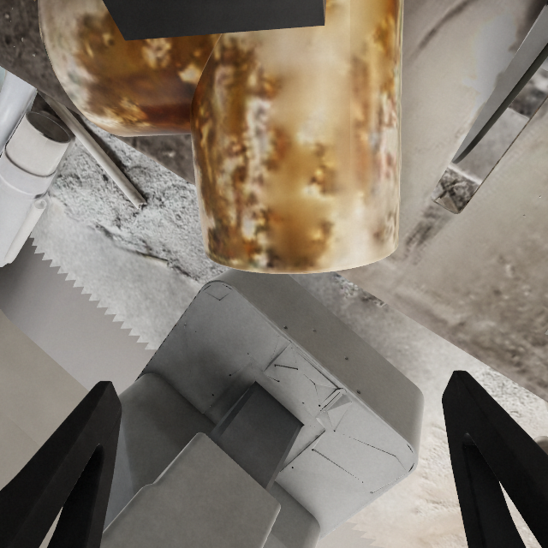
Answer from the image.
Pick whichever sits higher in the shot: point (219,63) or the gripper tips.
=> In the shot, point (219,63) appears higher than the gripper tips.
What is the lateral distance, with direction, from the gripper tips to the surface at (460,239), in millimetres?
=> That's 87 millimetres right.
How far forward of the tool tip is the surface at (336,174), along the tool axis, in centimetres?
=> That'd be 6.7 centimetres.
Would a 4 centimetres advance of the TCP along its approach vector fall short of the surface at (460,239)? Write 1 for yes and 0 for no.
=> 1
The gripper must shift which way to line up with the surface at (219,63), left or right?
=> Easy: left.
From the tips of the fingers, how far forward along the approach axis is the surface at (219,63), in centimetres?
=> That'd be 8.9 centimetres.
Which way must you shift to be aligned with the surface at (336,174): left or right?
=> Pretty sure it's right.
